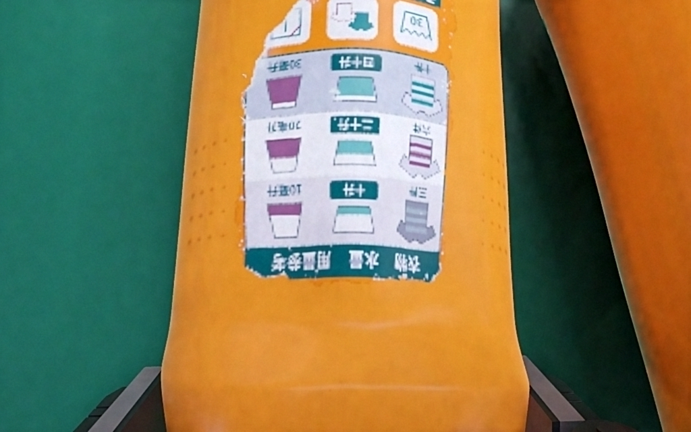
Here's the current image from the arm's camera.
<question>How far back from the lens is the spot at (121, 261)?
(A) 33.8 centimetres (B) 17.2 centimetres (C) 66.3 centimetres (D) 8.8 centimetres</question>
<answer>B</answer>
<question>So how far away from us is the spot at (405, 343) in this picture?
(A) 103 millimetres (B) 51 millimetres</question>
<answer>A</answer>
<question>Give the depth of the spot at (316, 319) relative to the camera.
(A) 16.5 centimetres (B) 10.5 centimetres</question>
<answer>B</answer>
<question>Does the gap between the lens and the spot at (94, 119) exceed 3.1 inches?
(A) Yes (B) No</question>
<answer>A</answer>
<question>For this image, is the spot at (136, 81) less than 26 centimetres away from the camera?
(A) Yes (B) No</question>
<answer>A</answer>
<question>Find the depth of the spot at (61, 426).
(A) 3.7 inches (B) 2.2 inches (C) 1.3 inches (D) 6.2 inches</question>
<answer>D</answer>
